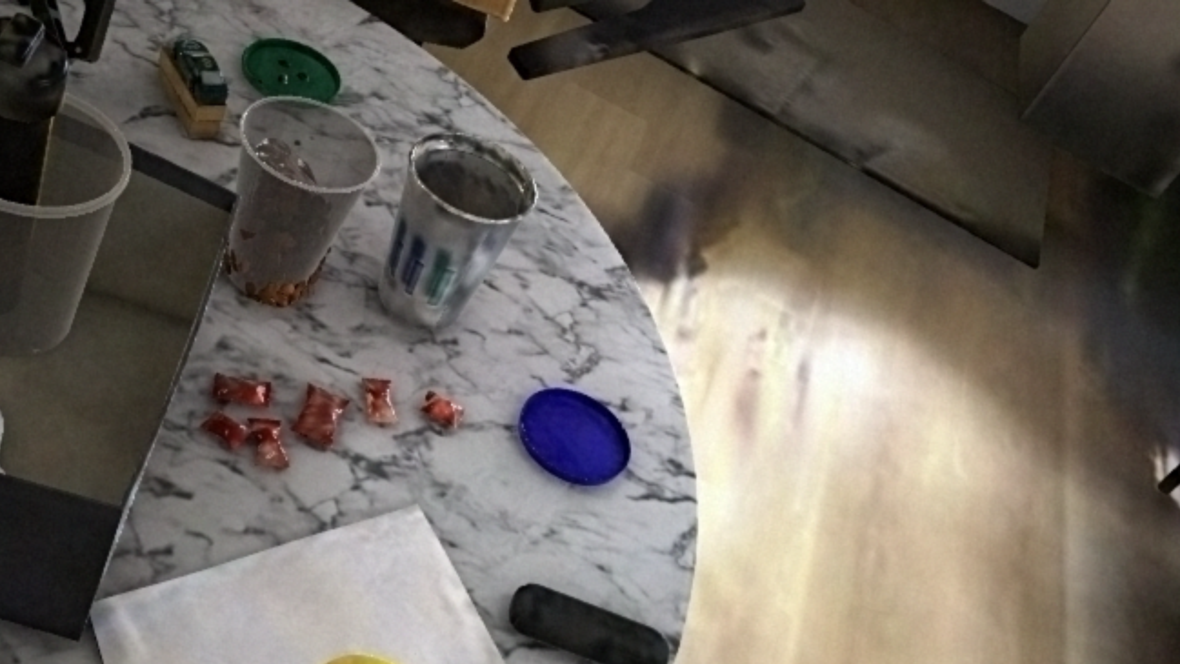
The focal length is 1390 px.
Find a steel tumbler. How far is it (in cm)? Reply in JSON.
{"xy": [446, 191], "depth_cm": 104.1}
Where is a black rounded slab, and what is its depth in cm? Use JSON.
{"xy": [568, 623], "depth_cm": 88.8}
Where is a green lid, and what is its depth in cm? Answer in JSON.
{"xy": [324, 86], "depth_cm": 120.0}
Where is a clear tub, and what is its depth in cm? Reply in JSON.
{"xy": [10, 257], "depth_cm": 81.1}
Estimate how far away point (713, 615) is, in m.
2.007
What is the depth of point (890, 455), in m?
2.399
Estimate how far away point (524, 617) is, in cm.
88.0
